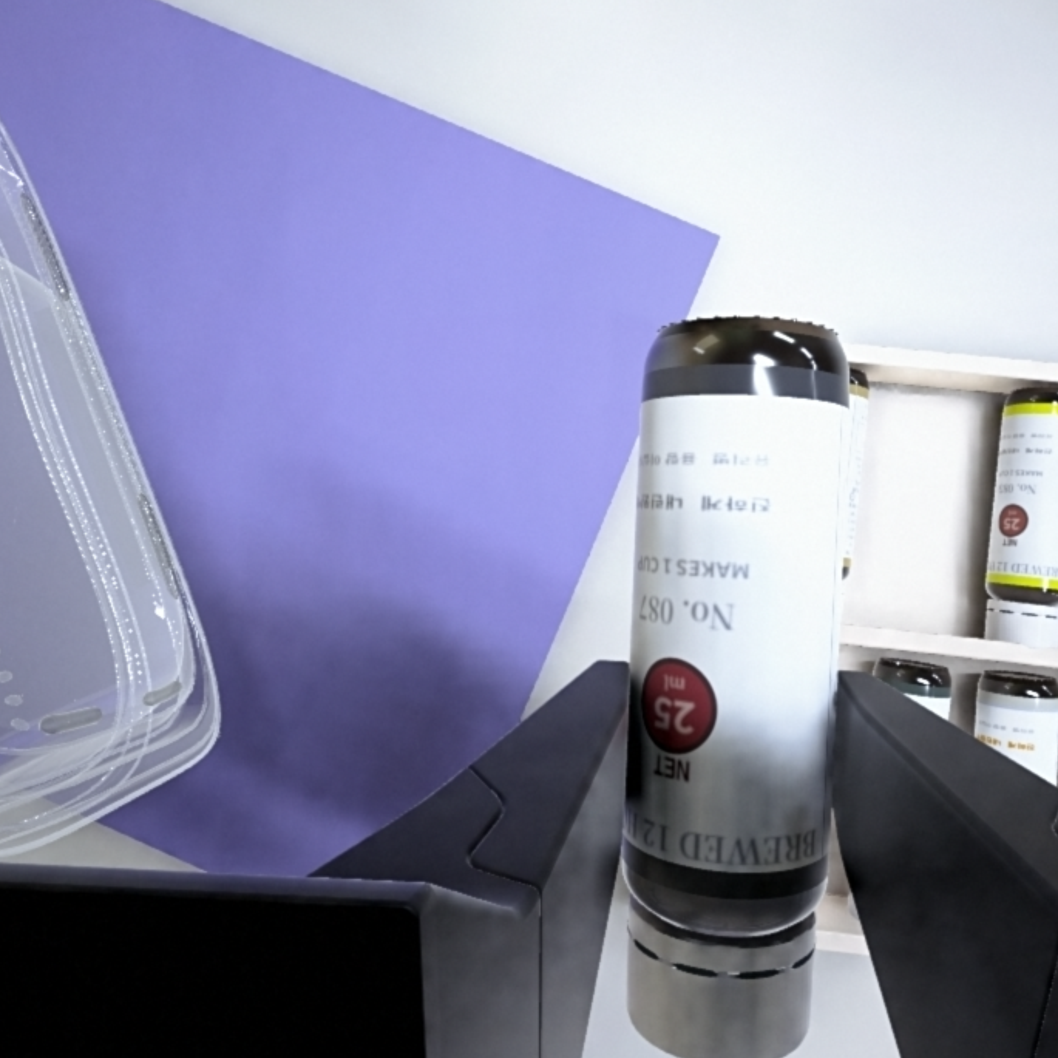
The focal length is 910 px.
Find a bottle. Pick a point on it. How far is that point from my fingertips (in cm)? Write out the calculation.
Where the fingertips would meet: pixel (718, 707), depth ≈ 11.1 cm
Bottle: pixel (697, 627), depth ≈ 9.6 cm
Ahead = object depth - fingertip depth = 9.6 - 11.1 = -1.5 cm
Right of the fingertips ≈ -0.4 cm
Down from the fingertips ≈ -1.1 cm
Total distance = √(ahead² + right² + down²) = √((-1.5)² + (-0.4)² + (-1.1)²) = 1.9 cm
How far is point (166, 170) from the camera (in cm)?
31.1
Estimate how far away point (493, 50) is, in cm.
31.1
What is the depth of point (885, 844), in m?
0.087
